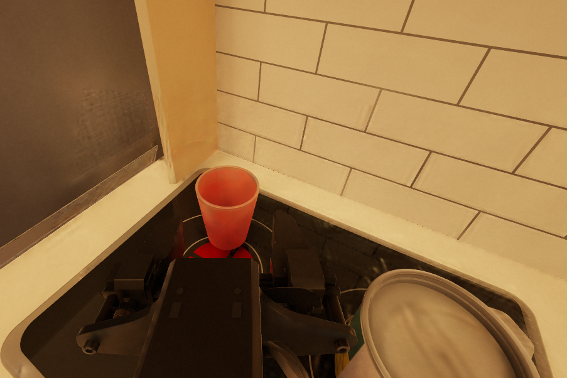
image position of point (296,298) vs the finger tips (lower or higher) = lower
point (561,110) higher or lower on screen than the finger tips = higher
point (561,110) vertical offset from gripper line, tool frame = up by 5.7 centimetres
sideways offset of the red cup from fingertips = left by 0.5 centimetres
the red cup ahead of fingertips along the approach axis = 1.5 centimetres
